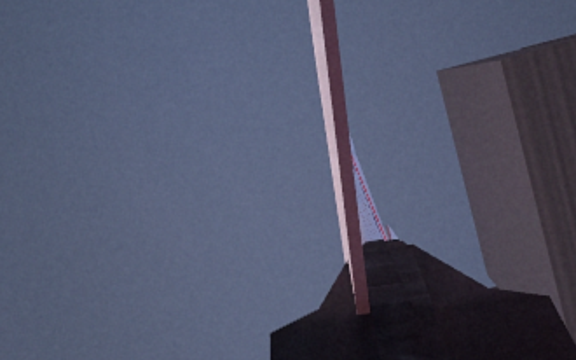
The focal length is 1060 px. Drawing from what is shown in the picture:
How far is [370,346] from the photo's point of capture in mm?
93

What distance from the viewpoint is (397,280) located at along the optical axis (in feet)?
0.356

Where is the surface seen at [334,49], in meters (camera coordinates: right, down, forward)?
(0.004, -0.011, 0.094)

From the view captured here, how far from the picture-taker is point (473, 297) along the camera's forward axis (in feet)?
0.332

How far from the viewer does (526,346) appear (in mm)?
89

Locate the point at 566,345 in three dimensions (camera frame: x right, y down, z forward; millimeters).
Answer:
(23, 14, 89)

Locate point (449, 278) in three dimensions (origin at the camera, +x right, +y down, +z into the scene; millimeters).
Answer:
(17, 10, 110)

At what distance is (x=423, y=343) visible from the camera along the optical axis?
9.1 centimetres

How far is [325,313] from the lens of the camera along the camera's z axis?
0.337 feet

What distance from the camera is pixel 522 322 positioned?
0.094 meters

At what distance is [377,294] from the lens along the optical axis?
103mm

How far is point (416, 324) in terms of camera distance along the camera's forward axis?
0.095 m
